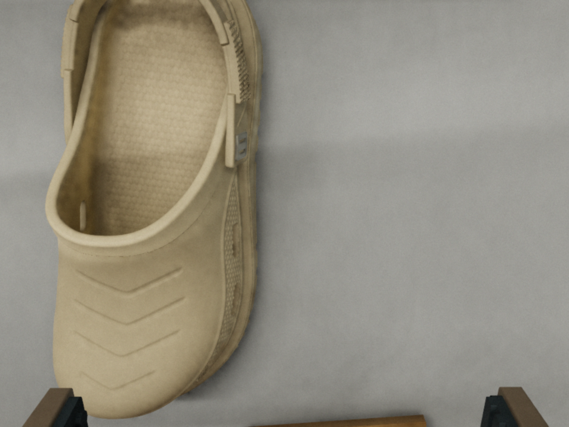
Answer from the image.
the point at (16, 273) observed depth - 34 centimetres
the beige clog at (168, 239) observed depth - 24 centimetres
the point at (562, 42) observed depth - 29 centimetres
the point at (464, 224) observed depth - 31 centimetres
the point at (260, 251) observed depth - 33 centimetres
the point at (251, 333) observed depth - 34 centimetres
